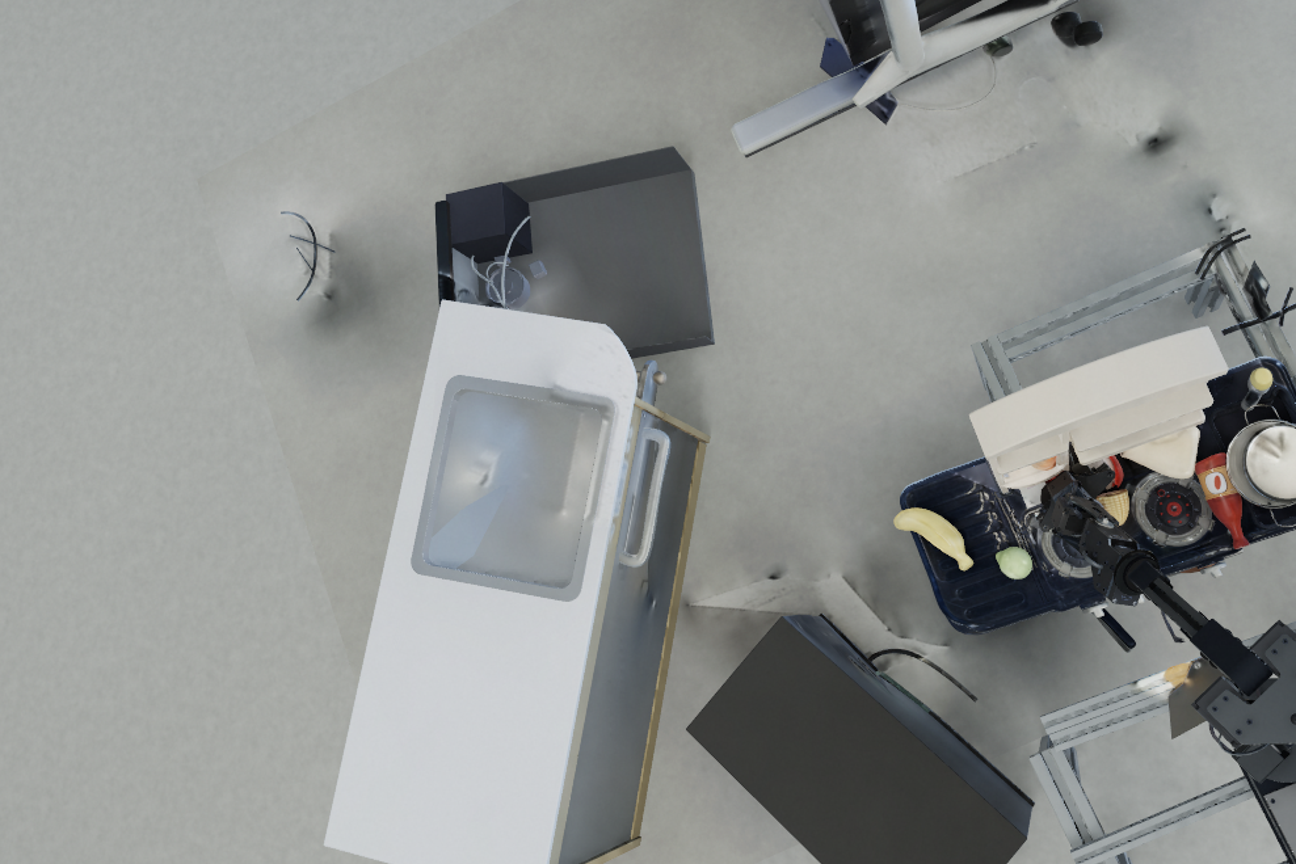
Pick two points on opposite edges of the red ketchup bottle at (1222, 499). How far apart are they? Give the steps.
Physical span ~ 10.1 cm
Opposite edges: (1208, 457), (1240, 547)
Span in the image = sqrt((1240 - 1208)**2 + (547 - 457)**2) = 96 px
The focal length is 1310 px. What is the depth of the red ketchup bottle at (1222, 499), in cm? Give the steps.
Depth = focal length * physical span / span in the image = 1310 * 10.1 / 96 = 137.8 cm
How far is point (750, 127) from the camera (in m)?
2.207
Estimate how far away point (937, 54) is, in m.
2.154
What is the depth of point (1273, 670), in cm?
107.3
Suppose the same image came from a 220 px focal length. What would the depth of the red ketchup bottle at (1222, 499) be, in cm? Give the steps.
Depth = focal length * physical span / span in the image = 220 * 10.1 / 96 = 23.1 cm
